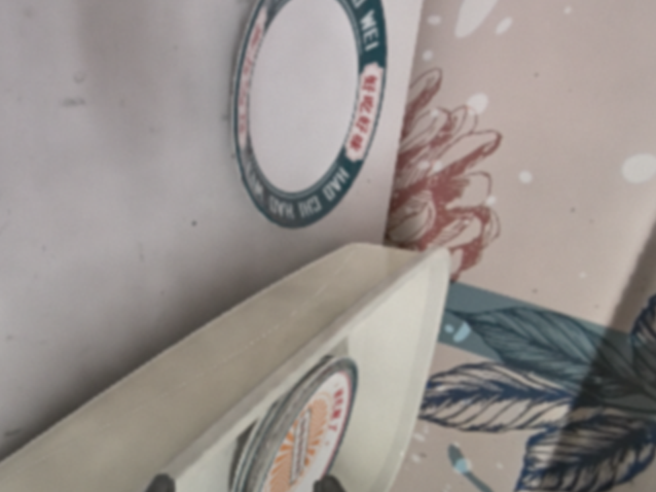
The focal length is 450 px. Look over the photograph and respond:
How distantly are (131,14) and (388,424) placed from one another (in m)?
0.498

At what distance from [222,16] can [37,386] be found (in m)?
0.211

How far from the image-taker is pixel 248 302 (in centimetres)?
30.5

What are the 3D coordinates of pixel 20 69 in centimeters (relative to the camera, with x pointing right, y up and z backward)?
(-12.0, 6.7, -15.2)

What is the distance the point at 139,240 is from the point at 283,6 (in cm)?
15.8

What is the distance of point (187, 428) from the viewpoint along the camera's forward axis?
195 millimetres

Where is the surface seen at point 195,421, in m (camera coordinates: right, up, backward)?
(-0.066, -0.082, -0.200)

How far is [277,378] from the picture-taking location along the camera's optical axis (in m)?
0.216

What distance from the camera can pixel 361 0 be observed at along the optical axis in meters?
0.322

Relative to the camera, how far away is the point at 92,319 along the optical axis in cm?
21.2

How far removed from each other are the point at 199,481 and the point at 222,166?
0.247 m

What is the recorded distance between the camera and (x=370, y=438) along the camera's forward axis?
0.552 m

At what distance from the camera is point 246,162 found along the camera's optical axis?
0.865 ft

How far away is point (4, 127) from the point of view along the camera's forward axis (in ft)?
0.501
